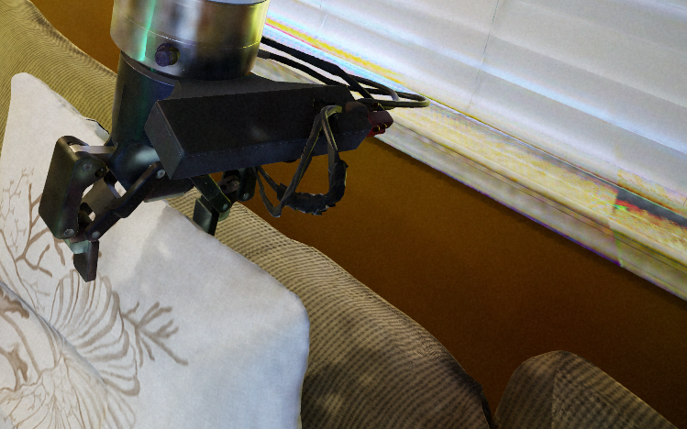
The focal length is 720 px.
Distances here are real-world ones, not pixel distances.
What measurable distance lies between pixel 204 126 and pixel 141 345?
0.195m

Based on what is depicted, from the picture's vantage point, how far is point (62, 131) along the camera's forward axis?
0.582m

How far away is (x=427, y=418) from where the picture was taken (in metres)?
0.553

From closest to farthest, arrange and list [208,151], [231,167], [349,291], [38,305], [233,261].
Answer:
[208,151] < [231,167] < [233,261] < [38,305] < [349,291]

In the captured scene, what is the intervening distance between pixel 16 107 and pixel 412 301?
0.640 metres

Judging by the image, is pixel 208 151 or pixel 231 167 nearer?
pixel 208 151

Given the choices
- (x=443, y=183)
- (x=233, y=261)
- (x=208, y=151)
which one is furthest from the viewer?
(x=443, y=183)

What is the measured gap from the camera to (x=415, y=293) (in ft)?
3.496

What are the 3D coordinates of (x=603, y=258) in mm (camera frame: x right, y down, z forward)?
(304, 51, 839)

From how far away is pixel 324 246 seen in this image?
118.5 cm

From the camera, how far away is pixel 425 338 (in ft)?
2.112

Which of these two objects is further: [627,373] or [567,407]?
[627,373]

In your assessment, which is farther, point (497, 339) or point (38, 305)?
point (497, 339)

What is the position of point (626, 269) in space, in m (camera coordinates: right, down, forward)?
(0.325, 0.064, 0.822)

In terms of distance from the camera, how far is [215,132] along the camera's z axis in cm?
36.5

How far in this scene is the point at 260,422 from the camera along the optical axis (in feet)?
1.495

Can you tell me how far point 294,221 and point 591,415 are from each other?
762 mm

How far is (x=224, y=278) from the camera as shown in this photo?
45.3 cm

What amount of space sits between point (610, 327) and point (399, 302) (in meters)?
0.334

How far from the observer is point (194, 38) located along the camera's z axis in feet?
1.275

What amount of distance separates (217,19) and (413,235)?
0.688 m

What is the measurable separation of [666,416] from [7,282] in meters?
0.719

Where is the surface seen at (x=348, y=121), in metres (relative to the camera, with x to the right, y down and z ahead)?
(0.003, -0.055, 0.424)
